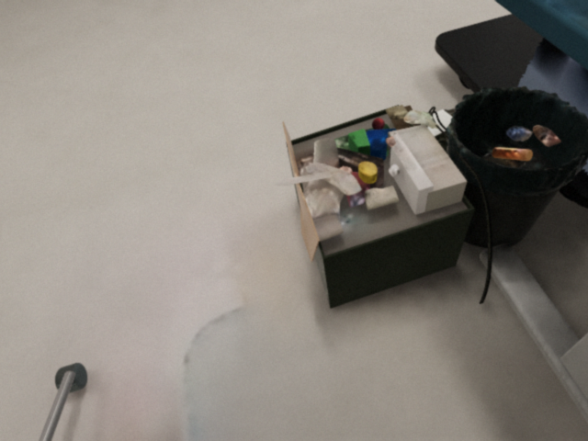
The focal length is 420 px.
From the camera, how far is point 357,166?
2.746 ft

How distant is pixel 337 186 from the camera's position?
791 mm

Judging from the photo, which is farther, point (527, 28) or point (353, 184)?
point (527, 28)

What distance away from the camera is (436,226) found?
79.2cm

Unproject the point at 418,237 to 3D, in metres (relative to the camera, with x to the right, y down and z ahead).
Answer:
(0.242, 0.033, 0.804)

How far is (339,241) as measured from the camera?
31.24 inches

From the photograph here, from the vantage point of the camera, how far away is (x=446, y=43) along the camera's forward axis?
1.257m

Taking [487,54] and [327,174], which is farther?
[487,54]

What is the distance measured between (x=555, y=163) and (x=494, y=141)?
0.430ft

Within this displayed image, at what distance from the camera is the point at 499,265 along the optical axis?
35.55 inches

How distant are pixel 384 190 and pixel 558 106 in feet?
1.289

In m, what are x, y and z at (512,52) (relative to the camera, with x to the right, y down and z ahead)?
(0.627, -0.479, 1.189)

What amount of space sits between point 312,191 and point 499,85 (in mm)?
665

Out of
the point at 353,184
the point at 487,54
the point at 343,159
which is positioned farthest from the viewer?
the point at 487,54

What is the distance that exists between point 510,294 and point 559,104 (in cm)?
39.3

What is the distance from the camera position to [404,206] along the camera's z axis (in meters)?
0.822

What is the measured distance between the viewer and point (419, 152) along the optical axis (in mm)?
821
